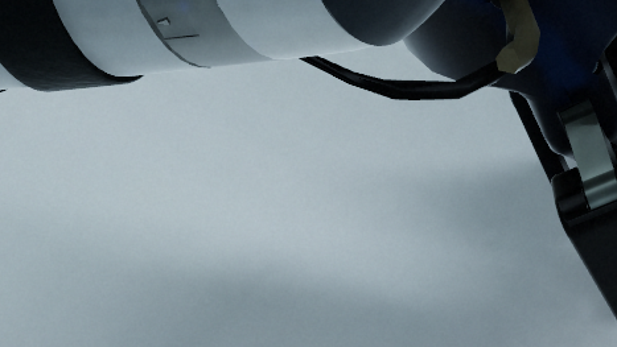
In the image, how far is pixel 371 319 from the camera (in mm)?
1435

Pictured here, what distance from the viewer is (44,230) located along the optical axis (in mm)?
1467

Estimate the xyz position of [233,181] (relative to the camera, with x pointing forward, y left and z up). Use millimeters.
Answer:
(1476, 22, -2)

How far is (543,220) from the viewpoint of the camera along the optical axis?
145.7 centimetres

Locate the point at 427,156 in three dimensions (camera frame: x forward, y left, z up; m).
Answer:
(1.478, -0.035, 0.005)

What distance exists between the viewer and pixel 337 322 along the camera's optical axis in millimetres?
1435

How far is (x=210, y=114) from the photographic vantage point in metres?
1.495

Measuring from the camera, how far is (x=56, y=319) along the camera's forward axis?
4.732 feet

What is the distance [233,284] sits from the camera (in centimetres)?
144.8

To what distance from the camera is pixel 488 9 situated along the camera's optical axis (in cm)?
129.3

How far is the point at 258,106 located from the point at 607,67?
0.189 m

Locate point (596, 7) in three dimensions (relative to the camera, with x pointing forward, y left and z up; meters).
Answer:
(1.304, -0.076, 0.044)

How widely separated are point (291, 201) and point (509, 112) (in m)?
0.073

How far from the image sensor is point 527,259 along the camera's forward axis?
1447mm
